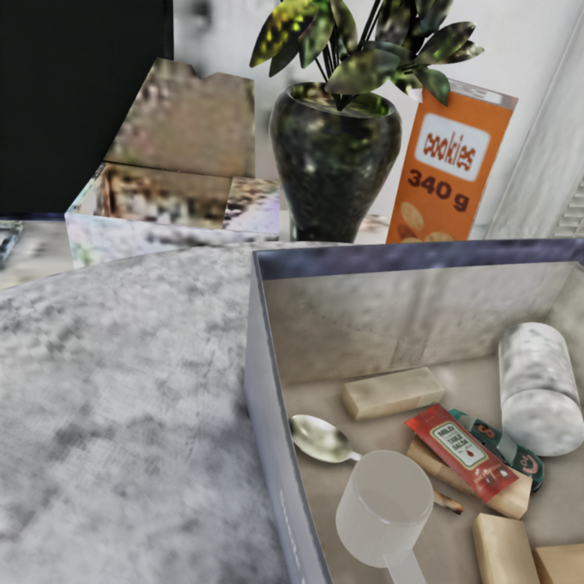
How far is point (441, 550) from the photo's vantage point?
264mm

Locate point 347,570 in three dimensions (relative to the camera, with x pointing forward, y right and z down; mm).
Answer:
(249, 30, 150)

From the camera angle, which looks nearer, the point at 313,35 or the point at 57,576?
the point at 57,576

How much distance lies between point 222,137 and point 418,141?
0.259 metres

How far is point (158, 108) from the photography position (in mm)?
585

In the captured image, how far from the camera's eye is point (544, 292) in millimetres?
381

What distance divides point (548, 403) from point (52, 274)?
614 mm

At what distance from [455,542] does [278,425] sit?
14.5 cm

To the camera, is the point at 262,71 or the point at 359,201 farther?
the point at 262,71

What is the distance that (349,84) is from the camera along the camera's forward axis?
0.534m

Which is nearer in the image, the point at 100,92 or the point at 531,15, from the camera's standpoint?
the point at 100,92

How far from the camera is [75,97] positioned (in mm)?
598

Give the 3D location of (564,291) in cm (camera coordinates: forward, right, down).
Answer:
(38.5, 22.7, 0.0)

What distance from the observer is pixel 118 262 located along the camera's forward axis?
454 mm

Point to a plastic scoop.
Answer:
[395, 516]

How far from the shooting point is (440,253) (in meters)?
0.325

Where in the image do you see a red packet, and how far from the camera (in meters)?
[464, 449], 0.295 meters

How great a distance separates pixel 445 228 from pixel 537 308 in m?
0.245

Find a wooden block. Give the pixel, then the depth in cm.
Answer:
(499, 554), 25.1 cm

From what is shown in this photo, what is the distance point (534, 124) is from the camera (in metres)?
1.061

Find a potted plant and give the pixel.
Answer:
(337, 168)
